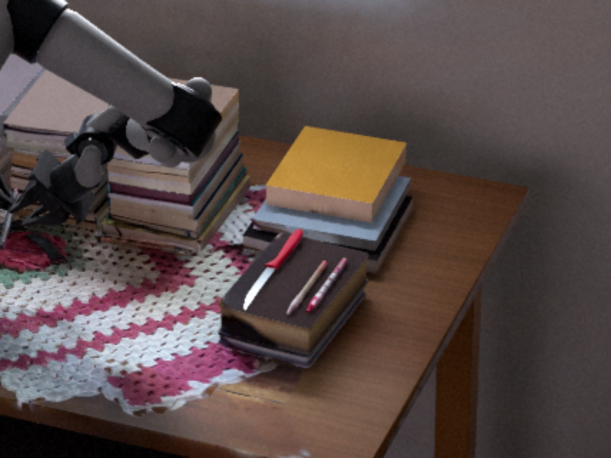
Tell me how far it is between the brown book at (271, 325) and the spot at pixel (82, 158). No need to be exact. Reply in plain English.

The brown book at (271, 325) and the spot at pixel (82, 158) are 1 foot apart.

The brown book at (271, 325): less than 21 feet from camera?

Yes

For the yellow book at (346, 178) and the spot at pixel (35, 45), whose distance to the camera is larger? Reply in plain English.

Comparing how far the yellow book at (346, 178) and the spot at pixel (35, 45) are from the camera, the farther is the yellow book at (346, 178).

